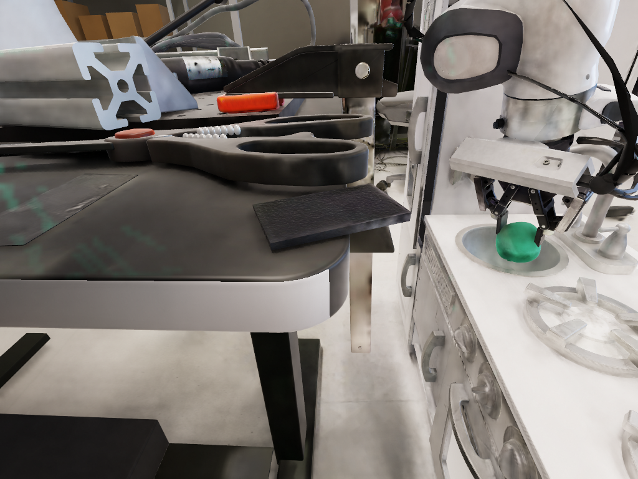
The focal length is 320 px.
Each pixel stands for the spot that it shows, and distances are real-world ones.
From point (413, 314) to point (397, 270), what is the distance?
9.81 inches

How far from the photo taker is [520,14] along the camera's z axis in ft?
1.012

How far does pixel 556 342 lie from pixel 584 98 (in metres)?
0.260

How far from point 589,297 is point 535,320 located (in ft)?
0.259

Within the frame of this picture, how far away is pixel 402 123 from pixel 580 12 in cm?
137.5

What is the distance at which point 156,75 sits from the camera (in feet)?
0.621

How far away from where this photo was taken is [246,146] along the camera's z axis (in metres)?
0.124

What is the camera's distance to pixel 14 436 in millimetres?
605

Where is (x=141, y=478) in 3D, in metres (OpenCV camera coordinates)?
(-0.322, 0.434, 0.575)

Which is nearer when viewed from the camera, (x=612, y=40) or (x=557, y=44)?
(x=557, y=44)

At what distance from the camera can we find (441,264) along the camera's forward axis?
54.9cm

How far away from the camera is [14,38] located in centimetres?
27.4

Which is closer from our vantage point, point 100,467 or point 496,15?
point 496,15

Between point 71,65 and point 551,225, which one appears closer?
point 71,65

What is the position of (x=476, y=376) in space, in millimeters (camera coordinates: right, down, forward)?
(201, 174, 404)

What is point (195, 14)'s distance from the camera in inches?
26.71

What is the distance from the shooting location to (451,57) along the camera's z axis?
1.159 feet
